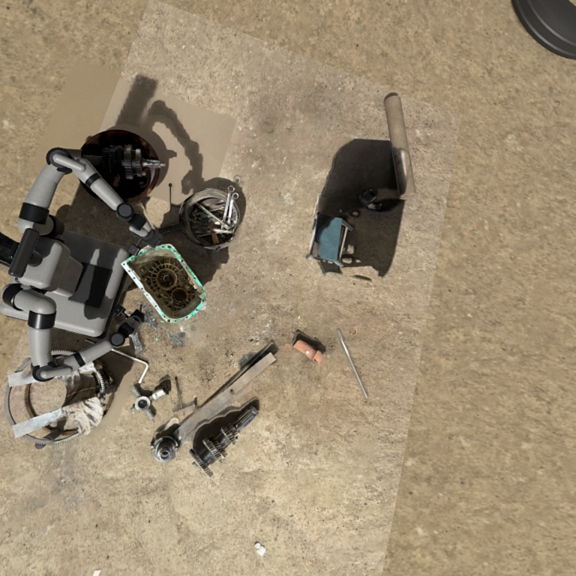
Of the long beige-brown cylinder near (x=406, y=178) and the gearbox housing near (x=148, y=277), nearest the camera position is the gearbox housing.
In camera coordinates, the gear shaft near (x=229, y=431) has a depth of 2.1 m.
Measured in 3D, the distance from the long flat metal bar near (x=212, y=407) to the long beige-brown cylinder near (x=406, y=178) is 1.8 m.
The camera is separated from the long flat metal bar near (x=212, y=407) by 2.1 m.
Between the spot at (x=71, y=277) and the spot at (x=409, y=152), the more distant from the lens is the spot at (x=409, y=152).
